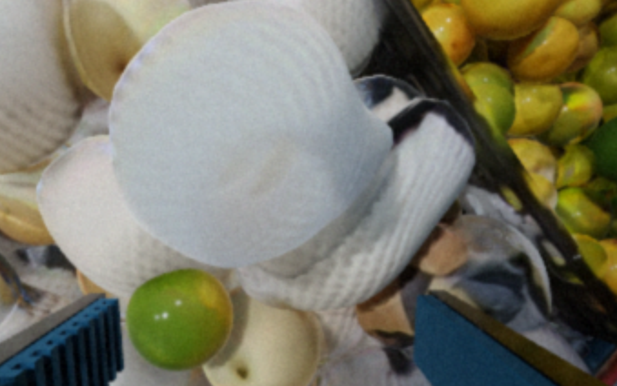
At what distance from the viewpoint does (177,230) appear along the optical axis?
0.134 m

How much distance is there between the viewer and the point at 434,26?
28.8 centimetres

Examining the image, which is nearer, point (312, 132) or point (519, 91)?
point (312, 132)

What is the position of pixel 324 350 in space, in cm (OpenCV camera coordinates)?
(1.0, 11.2, 26.3)

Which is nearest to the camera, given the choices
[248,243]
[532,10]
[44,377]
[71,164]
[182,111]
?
[44,377]

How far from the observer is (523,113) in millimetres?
323

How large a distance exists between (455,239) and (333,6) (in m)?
0.150

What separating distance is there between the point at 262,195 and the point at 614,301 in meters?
0.293

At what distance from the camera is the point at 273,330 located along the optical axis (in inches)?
8.68

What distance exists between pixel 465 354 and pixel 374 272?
0.130 m

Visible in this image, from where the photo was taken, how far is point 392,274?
200 mm

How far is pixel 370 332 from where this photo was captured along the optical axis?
26.4 centimetres

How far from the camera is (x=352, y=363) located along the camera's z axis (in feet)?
0.815

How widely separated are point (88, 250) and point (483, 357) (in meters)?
0.184

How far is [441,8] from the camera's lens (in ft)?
0.958

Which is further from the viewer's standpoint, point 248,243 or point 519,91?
point 519,91

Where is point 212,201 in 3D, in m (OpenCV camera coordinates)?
(-0.032, 0.004, 0.126)
